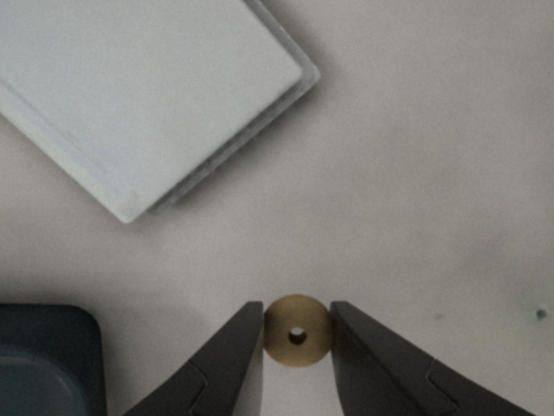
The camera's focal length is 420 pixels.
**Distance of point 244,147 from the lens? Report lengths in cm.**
That's 12.5 centimetres.

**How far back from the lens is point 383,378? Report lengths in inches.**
Approximately 2.7 inches.

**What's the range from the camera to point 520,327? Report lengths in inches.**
Approximately 5.9 inches.

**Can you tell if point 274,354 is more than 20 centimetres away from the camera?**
no

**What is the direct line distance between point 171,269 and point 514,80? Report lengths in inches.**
Roughly 4.7 inches in a straight line.

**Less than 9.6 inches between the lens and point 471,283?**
yes

